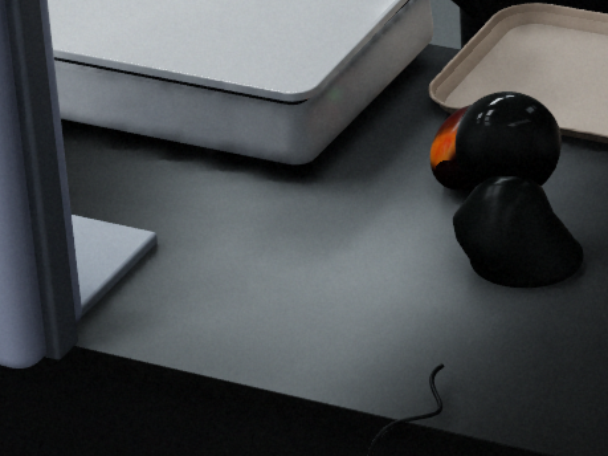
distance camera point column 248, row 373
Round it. I'd say 2.8 m.
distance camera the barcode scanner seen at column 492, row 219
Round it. I'd say 2.9 m.
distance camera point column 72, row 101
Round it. I'd say 3.2 m.
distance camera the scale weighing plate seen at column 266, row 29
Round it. I'd say 3.2 m.
